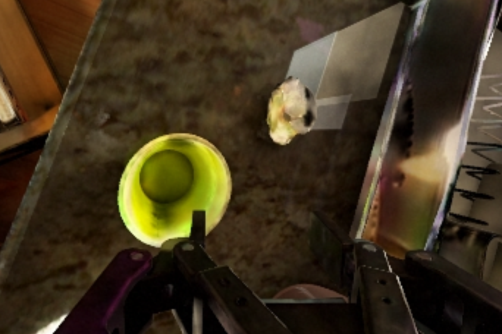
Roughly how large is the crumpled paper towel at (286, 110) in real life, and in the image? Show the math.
Actual size ≈ 5.5 cm
Edges: (267, 122), (313, 95)
Size in pixels = sqrt((313 - 267)^2 + (122 - 95)^2) = 53 px
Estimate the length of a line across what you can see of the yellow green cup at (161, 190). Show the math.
Actual size ≈ 8.0 cm
Edges: (119, 202), (229, 172)
Size in pixels = sqrt((229 - 119)^2 + (202 - 172)^2) = 114 px
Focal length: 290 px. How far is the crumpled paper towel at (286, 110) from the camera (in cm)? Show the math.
Distance = focal length * actual size / size in pixels = 290 * 5.5 / 53 = 30.1 cm
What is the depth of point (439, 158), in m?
0.26
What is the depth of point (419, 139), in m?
0.28
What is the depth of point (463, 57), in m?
0.27
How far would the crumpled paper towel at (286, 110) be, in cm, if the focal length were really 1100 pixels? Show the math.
Distance = focal length * actual size / size in pixels = 1100 * 5.5 / 53 = 114.2 cm
